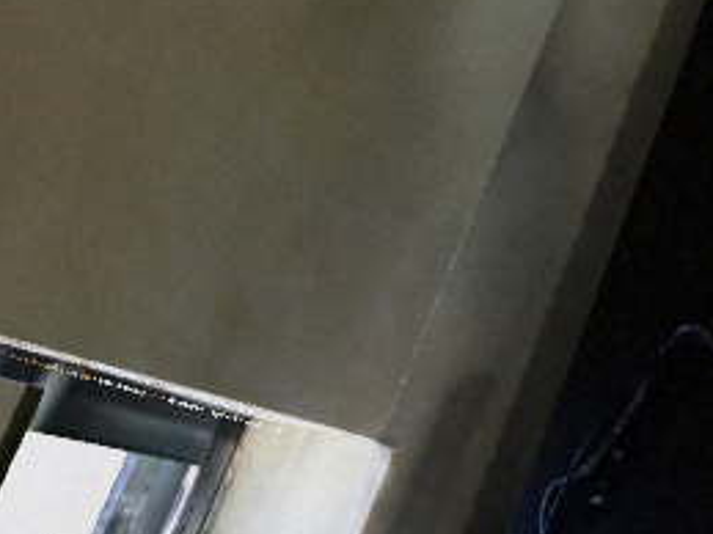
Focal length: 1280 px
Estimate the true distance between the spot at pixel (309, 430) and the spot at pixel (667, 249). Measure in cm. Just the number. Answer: 34
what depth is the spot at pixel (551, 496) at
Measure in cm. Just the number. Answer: 102
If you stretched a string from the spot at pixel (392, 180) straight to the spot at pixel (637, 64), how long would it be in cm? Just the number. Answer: 42
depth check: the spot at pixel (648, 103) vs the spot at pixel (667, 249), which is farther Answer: spot at pixel (648, 103)
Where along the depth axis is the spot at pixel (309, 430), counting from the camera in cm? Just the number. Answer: 110
